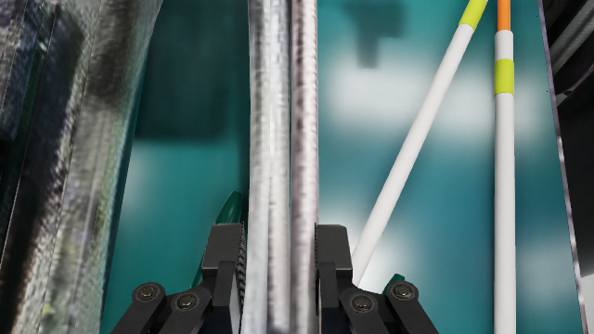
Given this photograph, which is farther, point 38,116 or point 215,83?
point 215,83

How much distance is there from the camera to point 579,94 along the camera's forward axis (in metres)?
0.360

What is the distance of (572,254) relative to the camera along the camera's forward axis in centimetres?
22.1

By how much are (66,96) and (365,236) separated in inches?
4.87

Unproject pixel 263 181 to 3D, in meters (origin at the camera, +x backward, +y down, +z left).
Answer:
(-0.160, 0.004, 0.010)

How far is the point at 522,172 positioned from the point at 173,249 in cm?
14.8

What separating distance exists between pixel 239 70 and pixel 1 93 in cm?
11.6

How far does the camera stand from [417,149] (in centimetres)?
22.9

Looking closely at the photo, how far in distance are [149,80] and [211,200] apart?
2.51 inches

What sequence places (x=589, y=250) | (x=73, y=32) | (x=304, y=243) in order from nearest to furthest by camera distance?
(x=304, y=243) < (x=73, y=32) < (x=589, y=250)

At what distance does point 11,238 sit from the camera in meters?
0.168

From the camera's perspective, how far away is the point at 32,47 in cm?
16.3

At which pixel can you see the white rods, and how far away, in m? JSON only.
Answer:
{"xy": [257, 68], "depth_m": 0.173}

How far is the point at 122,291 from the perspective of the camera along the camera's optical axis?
21.5cm

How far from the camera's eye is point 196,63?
0.250m

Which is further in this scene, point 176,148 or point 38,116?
point 176,148

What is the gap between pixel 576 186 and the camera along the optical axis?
364mm

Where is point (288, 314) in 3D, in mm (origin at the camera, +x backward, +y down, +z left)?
(-149, 40, 2)
